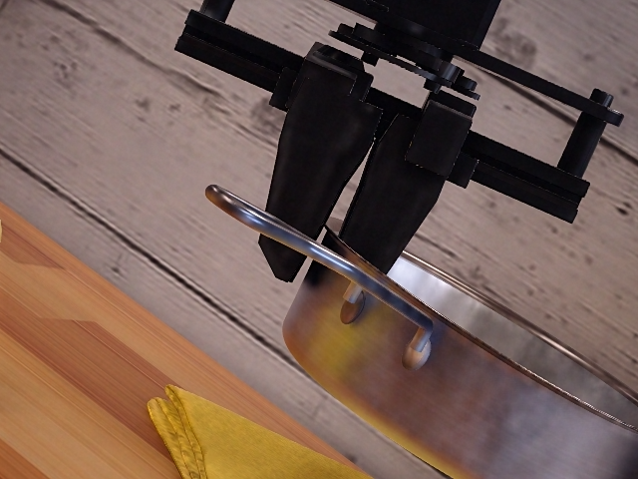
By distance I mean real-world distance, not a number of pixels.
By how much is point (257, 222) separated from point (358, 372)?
7.5cm

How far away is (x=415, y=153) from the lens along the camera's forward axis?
38.7cm

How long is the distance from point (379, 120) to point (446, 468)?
0.081 meters

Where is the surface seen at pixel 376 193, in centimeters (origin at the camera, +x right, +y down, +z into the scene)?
(1.3, -1.1, 39.1)

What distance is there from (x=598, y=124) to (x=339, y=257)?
0.324ft

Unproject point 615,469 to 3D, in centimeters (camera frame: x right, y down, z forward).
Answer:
(6.5, 5.0, 37.5)

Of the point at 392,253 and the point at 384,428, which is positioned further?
the point at 392,253

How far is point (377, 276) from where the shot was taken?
372mm

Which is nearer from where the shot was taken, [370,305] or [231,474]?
[370,305]

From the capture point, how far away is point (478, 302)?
0.451m

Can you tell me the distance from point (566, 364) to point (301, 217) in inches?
3.65

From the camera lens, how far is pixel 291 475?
0.438 meters

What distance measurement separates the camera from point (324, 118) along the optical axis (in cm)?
39.1

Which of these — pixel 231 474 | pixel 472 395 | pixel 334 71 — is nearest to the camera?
pixel 472 395

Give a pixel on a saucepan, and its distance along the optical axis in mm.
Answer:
[487, 388], 360 mm

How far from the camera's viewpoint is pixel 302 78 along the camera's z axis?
390 millimetres

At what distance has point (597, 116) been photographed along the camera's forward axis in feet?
1.294

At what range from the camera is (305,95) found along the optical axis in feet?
1.280
